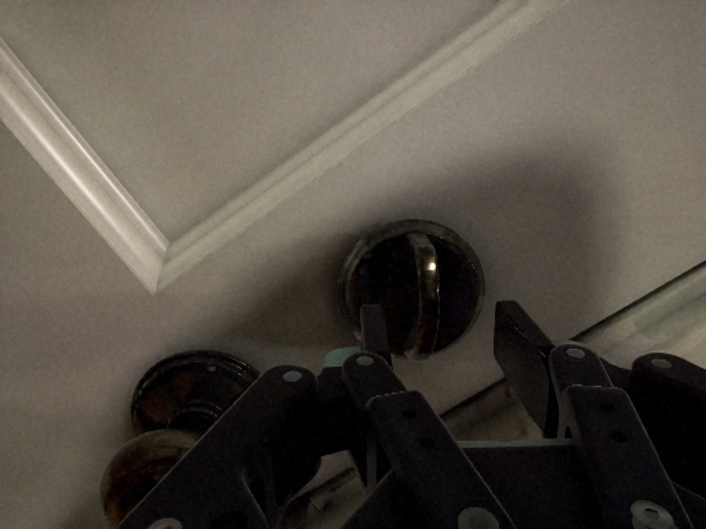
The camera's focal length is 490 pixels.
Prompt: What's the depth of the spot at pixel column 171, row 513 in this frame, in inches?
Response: Estimated at 3.1 in.

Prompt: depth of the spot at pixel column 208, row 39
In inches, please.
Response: It's about 7.8 in away.

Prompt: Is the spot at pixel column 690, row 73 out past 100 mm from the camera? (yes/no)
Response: yes

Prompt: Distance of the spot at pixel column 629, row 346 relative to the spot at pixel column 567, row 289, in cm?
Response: My estimate is 3.6 cm.

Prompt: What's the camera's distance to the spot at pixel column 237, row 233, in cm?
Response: 20.7 cm from the camera.

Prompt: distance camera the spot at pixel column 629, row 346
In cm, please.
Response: 21.2 cm or so.

